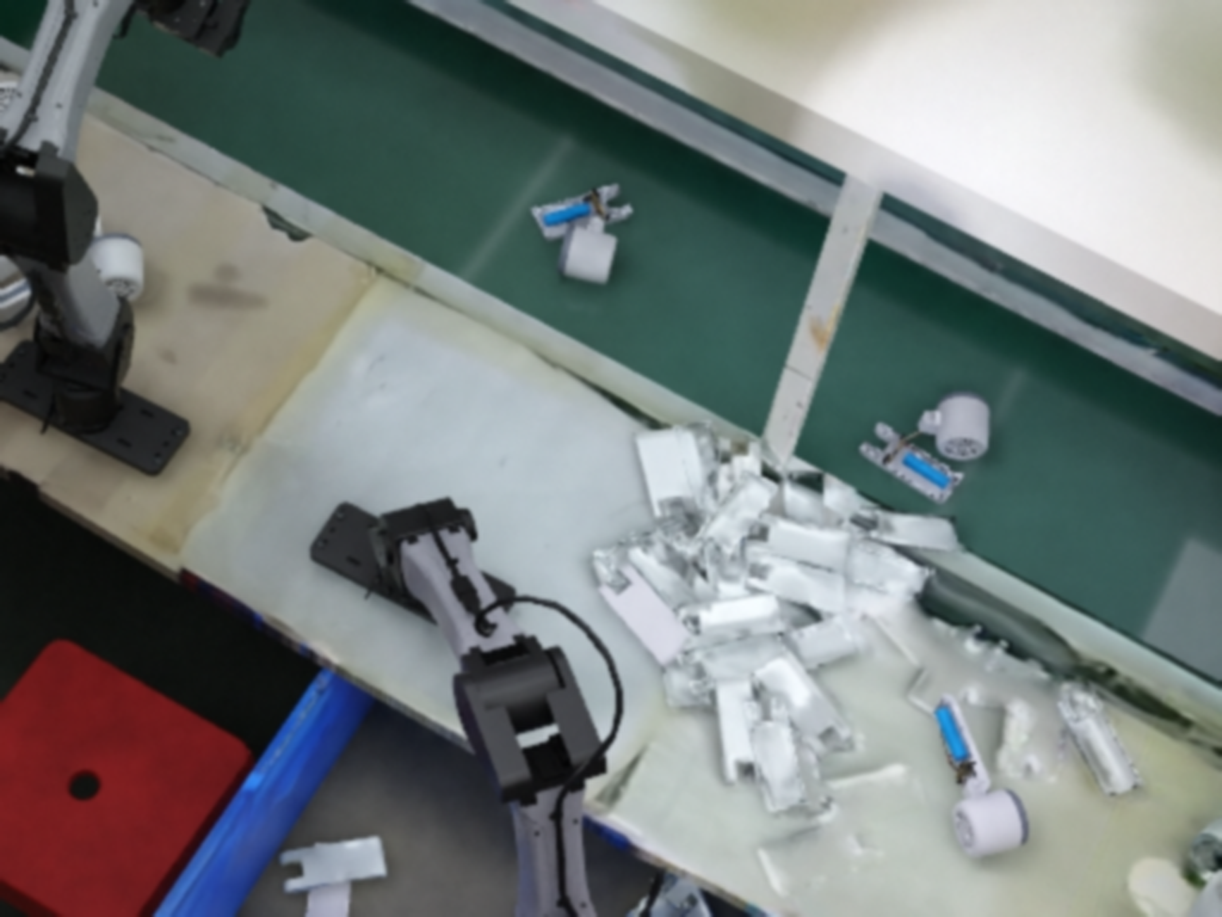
the white fan @ column 951, row 421, width
In feet, please. Reply in plain English. -> A gripper closing on the white fan @ column 951, row 421 needs an opening of about 0.2ft.
